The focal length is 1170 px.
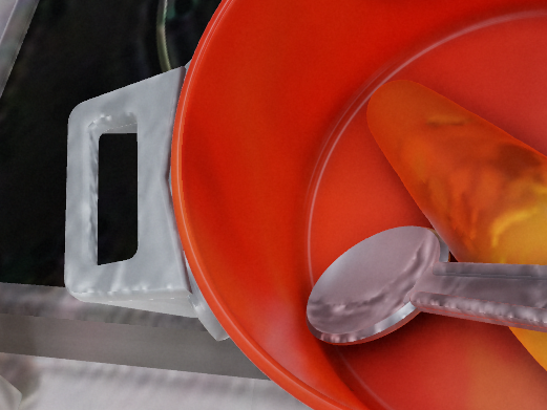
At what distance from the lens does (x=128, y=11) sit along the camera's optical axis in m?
0.244

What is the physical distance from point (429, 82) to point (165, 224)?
0.196ft

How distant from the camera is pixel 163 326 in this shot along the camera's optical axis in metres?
0.202

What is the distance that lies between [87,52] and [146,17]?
14 mm

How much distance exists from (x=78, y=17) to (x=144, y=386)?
0.086 metres

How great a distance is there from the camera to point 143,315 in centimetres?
20.4

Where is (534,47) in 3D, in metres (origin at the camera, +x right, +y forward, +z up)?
(0.042, 0.187, 0.025)

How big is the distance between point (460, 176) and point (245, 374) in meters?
0.058

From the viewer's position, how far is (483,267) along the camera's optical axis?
15.4 cm

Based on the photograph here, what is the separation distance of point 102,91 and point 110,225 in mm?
33

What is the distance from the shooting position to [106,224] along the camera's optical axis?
0.709 feet

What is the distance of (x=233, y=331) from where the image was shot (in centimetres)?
14.2

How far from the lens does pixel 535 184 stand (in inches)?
6.18

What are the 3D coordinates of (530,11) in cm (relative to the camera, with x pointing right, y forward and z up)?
(4.2, 18.9, 3.1)

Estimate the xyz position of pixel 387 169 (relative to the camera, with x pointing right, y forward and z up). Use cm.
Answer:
(1.8, 18.7, 0.6)

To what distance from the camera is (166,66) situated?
0.763 feet

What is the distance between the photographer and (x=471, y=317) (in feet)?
0.495
